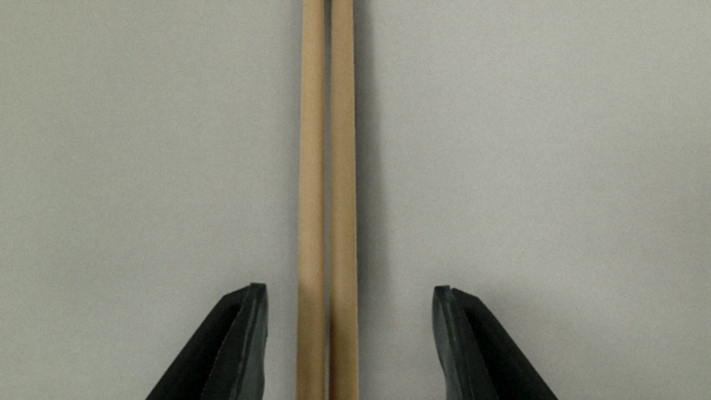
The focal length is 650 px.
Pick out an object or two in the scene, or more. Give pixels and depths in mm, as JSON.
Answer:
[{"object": "wooden chopsticks", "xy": [312, 179], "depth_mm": 143}]

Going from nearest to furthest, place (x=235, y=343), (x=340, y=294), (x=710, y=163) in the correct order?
1. (x=235, y=343)
2. (x=340, y=294)
3. (x=710, y=163)

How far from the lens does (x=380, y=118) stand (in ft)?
0.528

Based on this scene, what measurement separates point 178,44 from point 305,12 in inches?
1.38

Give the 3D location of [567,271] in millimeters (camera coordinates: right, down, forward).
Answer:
(50, 17, 155)

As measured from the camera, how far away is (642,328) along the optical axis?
6.00 inches

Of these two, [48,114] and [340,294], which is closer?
[340,294]

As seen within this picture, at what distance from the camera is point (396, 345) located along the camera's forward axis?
15.2 centimetres

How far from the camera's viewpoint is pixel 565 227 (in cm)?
15.6

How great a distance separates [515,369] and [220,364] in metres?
0.046

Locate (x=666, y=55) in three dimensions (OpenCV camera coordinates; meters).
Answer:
(0.077, -0.036, 0.163)

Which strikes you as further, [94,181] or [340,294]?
[94,181]

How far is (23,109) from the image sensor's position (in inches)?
6.37

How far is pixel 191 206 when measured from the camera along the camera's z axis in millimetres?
158

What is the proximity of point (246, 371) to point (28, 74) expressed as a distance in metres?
0.107

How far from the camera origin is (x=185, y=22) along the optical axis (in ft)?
0.542

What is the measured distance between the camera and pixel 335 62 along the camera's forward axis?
0.498ft

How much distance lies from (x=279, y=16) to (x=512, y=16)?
0.059 meters
